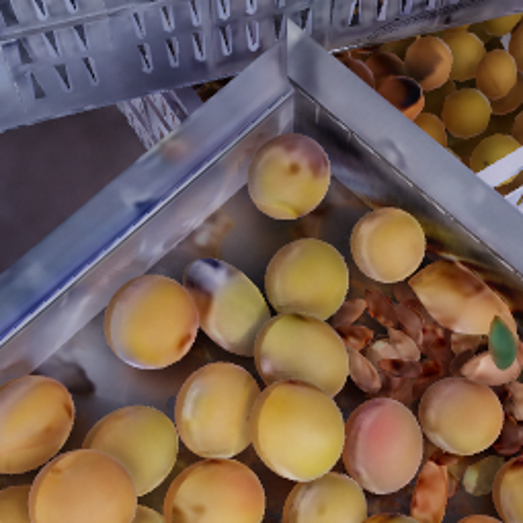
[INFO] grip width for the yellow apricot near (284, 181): 1.6 in
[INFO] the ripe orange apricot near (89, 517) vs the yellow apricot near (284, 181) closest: the ripe orange apricot
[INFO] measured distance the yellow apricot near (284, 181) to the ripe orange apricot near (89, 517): 7.3 in
